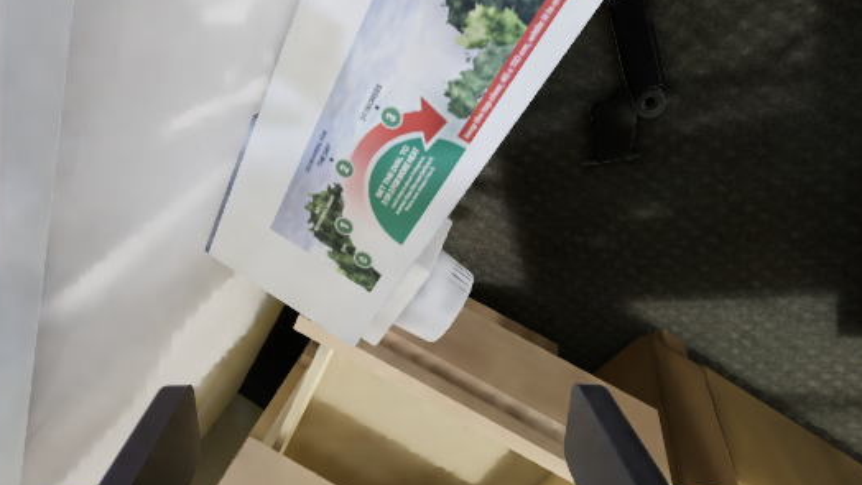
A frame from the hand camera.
<question>side-to-side offset of the white knob at column 440, row 313 from fingertips</question>
<answer>right 3.9 centimeters</answer>
<question>What planar move lines the claw up with the surface at column 423, row 81, no forward motion?</question>
<answer>right 2.1 centimeters, up 7.0 centimeters</answer>
<question>distance gripper fingertips→the surface at column 43, row 431?</question>
<answer>25.4 centimeters</answer>
<question>How should I move — left/right, up/down — so the gripper aims at the surface at column 185, row 41?</question>
<answer>left 7.4 centimeters, up 8.7 centimeters</answer>
